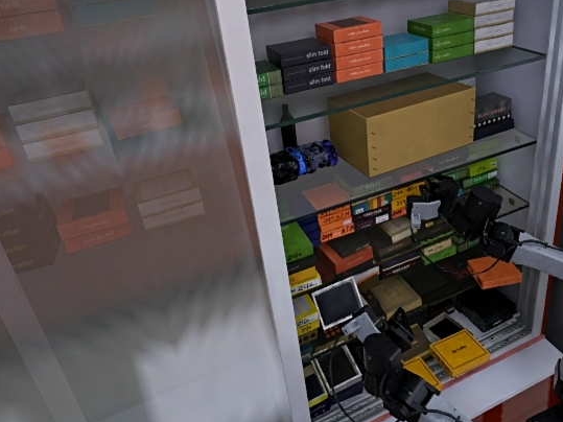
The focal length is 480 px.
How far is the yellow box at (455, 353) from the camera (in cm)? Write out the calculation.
Actual size ≈ 13.3 cm
Edges: (439, 362), (479, 342)
Size in pixels = √((479 − 439)² + (362 − 342)²) = 45 px
Depth = focal length × actual size ÷ size in pixels = 480 × 13.3 ÷ 45 = 141.9 cm
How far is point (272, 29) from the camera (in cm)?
113.4
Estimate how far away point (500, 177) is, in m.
1.411
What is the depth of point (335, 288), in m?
1.261
